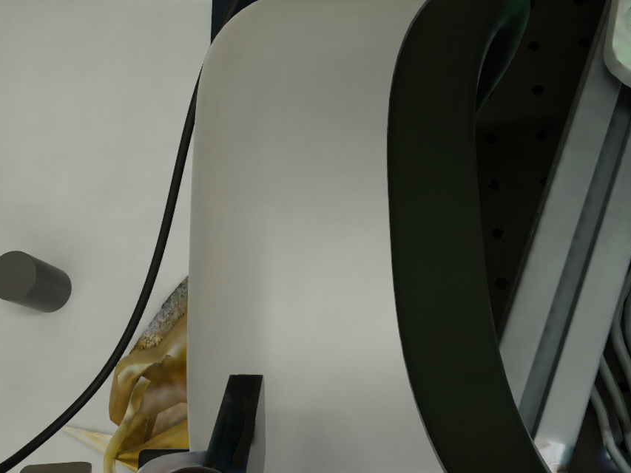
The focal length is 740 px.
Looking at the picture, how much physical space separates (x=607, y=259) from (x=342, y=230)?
0.519ft

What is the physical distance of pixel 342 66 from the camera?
0.717 ft

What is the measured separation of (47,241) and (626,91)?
104.4cm

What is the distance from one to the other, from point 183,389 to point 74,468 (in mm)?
908

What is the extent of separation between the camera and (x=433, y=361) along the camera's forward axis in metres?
0.192

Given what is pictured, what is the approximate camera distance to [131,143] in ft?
4.046

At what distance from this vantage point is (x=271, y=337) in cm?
19.6

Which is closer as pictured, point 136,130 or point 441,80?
point 441,80

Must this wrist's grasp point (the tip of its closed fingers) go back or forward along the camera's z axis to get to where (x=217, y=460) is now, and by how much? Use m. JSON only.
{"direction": "back", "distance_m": 0.047}

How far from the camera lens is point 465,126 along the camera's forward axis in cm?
20.8

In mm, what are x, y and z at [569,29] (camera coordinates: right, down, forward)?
(132, -108, 384)

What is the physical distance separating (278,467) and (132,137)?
1109 mm

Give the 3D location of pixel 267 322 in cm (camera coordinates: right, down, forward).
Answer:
(-1.3, 2.3, 19.8)

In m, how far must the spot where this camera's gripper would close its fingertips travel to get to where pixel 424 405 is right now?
0.025

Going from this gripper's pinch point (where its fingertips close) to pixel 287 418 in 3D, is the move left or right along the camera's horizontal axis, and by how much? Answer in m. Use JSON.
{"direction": "left", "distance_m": 0.039}

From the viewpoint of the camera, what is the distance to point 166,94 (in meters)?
1.248

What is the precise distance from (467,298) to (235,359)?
64 millimetres

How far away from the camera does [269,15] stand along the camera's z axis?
0.233 meters

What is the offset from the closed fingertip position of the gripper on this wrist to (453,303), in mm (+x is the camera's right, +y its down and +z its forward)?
(5, -18, 26)

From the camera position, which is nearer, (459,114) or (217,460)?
(217,460)

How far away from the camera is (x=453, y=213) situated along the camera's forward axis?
0.200 metres

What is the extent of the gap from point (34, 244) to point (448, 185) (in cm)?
112.0

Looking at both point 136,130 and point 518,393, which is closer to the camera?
point 518,393

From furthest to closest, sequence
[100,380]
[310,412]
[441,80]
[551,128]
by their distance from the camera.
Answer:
[100,380], [551,128], [441,80], [310,412]

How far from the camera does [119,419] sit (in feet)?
3.176

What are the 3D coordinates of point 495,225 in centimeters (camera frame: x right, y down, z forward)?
(8.8, -0.5, 36.1)

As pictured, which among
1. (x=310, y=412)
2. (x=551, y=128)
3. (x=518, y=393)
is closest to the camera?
(x=310, y=412)
